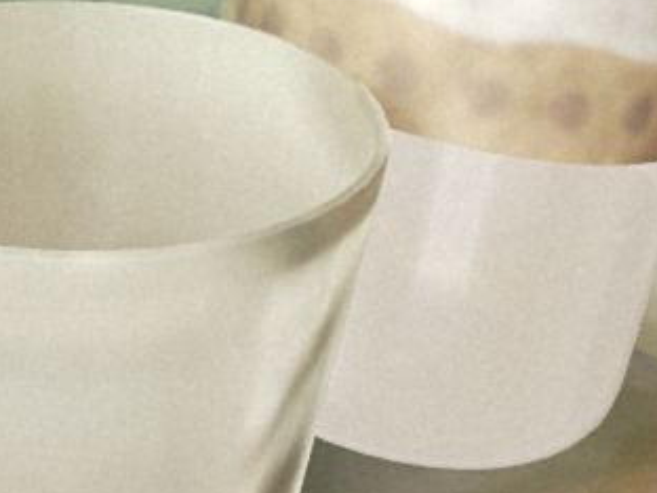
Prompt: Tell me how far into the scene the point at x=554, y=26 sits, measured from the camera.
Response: 190 millimeters or so.

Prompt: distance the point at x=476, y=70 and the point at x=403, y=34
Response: My estimate is 11 millimeters.

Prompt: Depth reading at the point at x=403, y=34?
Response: About 194 millimeters.

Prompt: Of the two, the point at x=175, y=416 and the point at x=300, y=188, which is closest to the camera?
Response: The point at x=175, y=416 is closer to the camera.

